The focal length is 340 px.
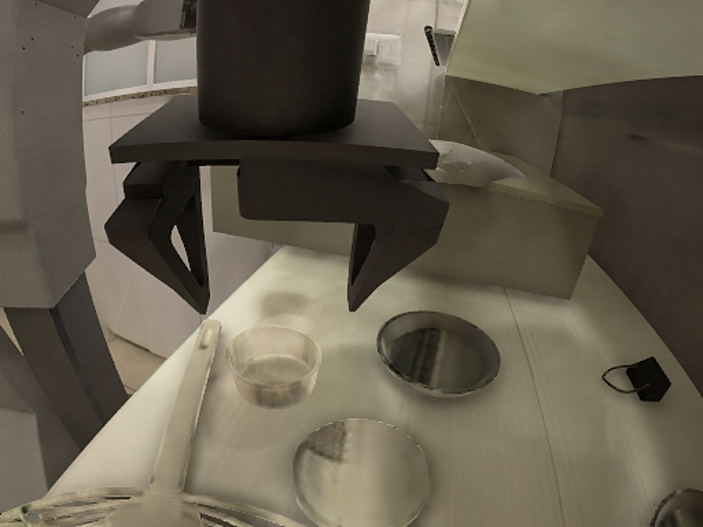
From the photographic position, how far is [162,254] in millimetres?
113

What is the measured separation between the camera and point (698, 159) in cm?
21.7

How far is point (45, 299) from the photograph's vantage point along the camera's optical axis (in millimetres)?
316

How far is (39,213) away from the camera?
293 millimetres

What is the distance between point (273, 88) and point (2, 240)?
454mm

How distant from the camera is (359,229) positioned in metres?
0.169

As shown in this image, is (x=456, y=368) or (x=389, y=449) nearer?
(x=389, y=449)

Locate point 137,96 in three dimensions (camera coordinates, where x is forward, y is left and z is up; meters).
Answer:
(0.823, 0.656, 0.513)

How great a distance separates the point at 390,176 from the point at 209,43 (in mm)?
70

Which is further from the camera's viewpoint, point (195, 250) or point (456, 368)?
point (456, 368)

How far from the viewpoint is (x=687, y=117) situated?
22.7 centimetres

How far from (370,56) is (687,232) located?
2.279 ft

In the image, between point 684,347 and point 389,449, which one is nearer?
point 389,449

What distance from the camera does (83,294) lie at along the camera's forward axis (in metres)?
0.433

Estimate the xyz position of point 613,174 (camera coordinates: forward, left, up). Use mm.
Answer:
(410, -405, 137)

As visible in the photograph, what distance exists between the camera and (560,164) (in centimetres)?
62.6

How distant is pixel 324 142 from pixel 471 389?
0.166 meters

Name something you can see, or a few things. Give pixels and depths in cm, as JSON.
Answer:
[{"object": "small black block", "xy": [647, 384], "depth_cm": 18.4}, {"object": "small clear cup", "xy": [286, 378], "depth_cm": 20.2}, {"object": "dark round bowl", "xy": [452, 341], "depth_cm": 24.9}]
